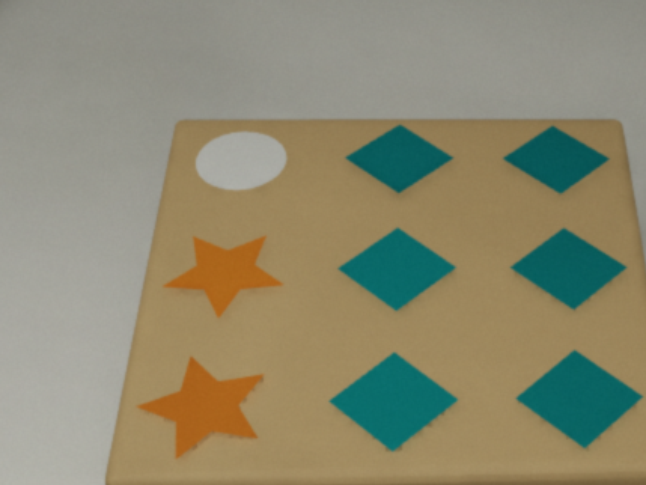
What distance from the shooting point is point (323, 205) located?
16.1 cm

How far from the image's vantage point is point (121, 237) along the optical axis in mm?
246

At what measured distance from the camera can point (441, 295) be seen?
0.489 feet

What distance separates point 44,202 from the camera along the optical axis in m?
0.25

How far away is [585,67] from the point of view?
10.86 inches

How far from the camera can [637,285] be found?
14.8cm

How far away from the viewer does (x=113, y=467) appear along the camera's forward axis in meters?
0.14

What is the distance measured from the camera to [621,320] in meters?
0.14

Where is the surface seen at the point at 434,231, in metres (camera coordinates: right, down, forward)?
(0.013, -0.001, 0.157)

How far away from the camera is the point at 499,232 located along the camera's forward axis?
156mm

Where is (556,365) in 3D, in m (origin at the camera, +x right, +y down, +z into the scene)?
(0.024, 0.013, 0.140)
